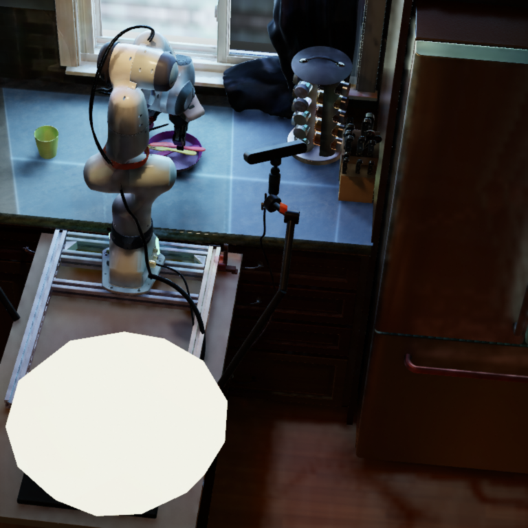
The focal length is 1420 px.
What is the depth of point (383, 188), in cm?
408.6
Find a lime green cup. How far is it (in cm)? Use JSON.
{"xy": [47, 144], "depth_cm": 439.0}
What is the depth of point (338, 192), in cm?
439.8
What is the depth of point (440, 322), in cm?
420.9
